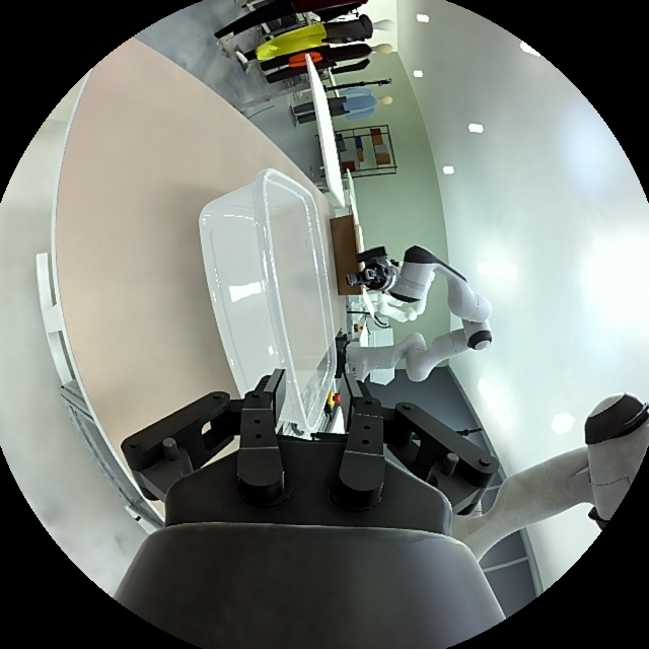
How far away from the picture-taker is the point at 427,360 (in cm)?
97.5

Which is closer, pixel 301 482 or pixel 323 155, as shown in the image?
pixel 301 482

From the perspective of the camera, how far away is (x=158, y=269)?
0.187 m

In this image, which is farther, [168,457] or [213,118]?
[213,118]

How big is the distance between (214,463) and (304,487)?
0.029 m

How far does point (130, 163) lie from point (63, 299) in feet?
0.447

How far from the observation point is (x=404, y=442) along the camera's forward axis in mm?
102

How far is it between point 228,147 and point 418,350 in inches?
40.35

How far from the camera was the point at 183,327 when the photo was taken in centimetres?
21.9

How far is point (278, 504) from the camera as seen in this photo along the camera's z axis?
4.8cm

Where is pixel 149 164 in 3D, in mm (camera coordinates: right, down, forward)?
(-174, -159, 153)

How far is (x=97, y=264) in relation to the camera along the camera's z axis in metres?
0.121

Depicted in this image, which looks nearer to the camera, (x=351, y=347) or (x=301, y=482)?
(x=301, y=482)

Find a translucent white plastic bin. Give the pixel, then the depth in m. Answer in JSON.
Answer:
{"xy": [285, 270], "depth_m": 0.410}

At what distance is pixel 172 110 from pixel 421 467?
389mm

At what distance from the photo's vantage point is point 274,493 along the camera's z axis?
49mm

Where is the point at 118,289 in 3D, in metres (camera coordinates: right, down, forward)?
(-0.169, -0.029, 0.142)

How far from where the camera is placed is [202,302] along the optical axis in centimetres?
25.0
